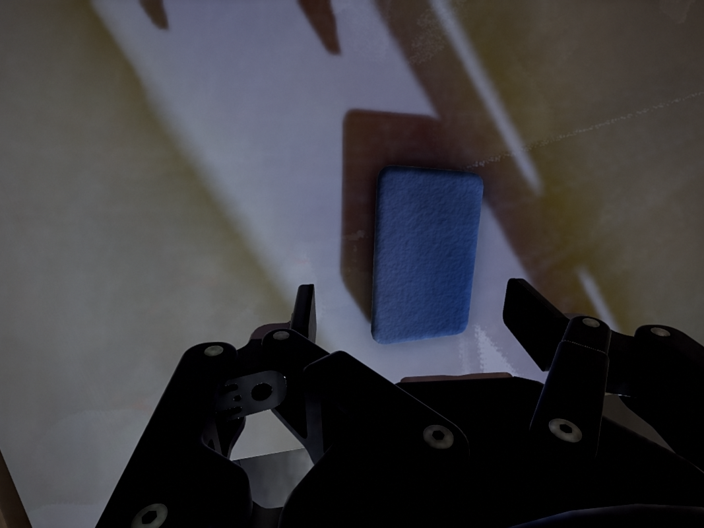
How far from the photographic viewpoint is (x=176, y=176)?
23.4 centimetres

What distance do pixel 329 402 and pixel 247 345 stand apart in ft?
0.124

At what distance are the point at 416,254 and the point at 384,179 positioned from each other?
4.6 cm

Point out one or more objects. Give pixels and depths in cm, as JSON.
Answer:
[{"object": "blue sponge", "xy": [411, 197], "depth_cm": 20.8}]

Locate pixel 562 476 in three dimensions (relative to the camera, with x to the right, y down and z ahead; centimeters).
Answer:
(4.0, 4.0, 6.8)

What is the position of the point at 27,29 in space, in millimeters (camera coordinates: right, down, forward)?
(-187, -135, 225)

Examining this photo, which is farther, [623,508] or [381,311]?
[381,311]

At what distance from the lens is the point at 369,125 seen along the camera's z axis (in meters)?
0.222

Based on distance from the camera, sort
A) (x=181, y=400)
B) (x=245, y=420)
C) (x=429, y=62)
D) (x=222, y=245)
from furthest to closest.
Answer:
(x=222, y=245) → (x=429, y=62) → (x=245, y=420) → (x=181, y=400)

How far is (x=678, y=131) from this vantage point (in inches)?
8.30

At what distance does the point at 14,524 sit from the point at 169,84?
445 millimetres

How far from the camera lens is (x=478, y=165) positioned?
0.727 ft

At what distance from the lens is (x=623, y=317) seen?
232mm

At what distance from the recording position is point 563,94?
212 millimetres

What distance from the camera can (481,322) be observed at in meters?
0.239

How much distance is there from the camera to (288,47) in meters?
0.217

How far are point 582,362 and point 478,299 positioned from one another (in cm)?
14.9

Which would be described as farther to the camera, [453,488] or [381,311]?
[381,311]
